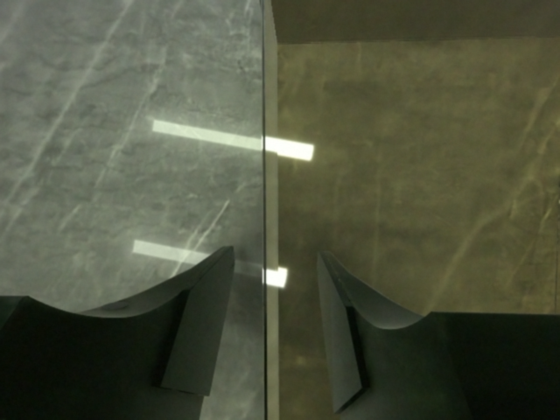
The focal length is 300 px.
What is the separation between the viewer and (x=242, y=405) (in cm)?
17.8

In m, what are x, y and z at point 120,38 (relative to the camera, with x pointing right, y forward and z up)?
(-0.091, 0.171, 0.097)

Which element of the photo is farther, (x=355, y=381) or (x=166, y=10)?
(x=166, y=10)

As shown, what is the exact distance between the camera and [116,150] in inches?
6.86

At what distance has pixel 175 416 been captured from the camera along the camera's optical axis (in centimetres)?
9.1

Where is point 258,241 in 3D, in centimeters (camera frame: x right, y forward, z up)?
(-1.2, 17.3, -1.8)

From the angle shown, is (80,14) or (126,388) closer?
(126,388)

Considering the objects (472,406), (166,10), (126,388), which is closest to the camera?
(472,406)

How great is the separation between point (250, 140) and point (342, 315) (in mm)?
114

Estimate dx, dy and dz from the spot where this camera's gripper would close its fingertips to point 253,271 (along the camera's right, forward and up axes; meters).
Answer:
(-0.012, 0.028, -0.017)

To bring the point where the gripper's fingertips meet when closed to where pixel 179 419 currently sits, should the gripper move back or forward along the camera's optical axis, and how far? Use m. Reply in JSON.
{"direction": "back", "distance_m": 0.051}

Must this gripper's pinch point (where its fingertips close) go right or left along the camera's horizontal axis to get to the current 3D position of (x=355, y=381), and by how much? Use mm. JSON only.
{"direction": "right", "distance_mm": 22}

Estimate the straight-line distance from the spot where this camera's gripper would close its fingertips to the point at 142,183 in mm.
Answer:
89

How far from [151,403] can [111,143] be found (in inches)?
5.78

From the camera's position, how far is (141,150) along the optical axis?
0.569 ft

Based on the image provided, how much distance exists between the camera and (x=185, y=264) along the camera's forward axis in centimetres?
17.6

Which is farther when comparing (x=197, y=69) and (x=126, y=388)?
(x=197, y=69)

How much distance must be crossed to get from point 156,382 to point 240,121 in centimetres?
13.3

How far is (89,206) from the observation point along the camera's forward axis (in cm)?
17.6

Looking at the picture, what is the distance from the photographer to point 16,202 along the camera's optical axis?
17.8cm

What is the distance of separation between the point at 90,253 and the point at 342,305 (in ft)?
0.52

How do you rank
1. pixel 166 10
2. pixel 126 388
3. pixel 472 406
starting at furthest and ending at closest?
1. pixel 166 10
2. pixel 126 388
3. pixel 472 406

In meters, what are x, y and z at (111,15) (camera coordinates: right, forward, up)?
(-0.095, 0.171, 0.110)

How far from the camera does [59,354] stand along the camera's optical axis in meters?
0.04

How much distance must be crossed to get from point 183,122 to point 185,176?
0.101 feet

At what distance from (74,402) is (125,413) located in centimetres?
1.9

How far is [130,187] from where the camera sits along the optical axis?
0.574ft
